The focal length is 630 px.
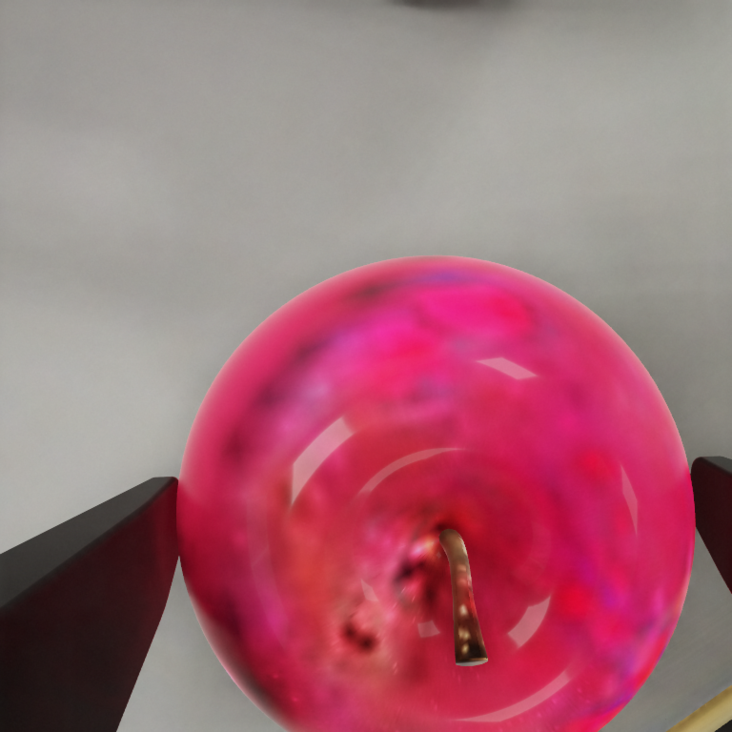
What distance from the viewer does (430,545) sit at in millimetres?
88

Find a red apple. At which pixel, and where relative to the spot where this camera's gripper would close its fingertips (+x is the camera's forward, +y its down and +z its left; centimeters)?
(421,428), offset (-3.1, -1.5, 0.5)

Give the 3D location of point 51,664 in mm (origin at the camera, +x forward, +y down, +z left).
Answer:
(70, 33, 35)

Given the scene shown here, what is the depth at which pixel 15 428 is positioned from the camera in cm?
14.7

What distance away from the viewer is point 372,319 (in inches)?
3.24

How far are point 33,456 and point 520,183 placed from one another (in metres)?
0.13

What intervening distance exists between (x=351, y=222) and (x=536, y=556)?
0.09 metres

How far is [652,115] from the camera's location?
0.476 feet

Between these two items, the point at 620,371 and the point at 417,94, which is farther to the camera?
the point at 417,94

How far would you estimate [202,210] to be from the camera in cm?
14.5

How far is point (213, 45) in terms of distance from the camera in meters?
0.14

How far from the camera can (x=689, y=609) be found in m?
0.15

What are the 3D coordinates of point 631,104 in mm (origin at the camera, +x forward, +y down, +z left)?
(145, -60, -61)

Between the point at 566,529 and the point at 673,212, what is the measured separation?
0.327ft

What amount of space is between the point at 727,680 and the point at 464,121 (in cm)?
14.8

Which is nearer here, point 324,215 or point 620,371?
point 620,371

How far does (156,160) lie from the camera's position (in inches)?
5.66
